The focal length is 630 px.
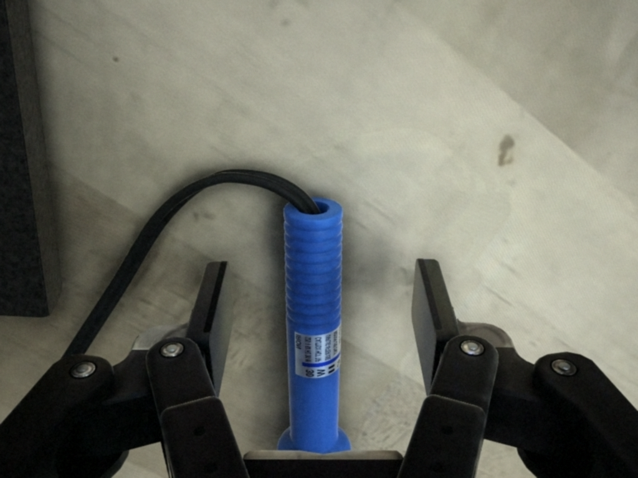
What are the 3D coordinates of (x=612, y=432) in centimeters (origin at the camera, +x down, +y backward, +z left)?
(3.7, -11.9, -5.5)

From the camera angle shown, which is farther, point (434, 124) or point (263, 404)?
point (263, 404)

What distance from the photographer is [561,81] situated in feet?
0.561

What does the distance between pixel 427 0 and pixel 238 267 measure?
0.094 metres

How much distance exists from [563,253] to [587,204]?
18 millimetres

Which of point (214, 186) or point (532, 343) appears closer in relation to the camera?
point (214, 186)

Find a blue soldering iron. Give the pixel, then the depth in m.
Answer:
(319, 254), 0.175 m

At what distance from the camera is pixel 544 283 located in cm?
20.4

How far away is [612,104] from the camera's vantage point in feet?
0.574

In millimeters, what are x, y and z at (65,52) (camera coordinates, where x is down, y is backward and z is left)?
(-48, -162, 65)

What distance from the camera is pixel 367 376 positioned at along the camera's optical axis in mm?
220

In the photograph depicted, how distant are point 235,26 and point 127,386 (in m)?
0.092

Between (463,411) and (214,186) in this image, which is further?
(214,186)

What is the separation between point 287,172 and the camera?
181mm

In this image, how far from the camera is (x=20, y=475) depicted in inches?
4.43

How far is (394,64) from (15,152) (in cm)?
9.9

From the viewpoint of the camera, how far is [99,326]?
19.1 centimetres

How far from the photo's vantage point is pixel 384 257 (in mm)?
196
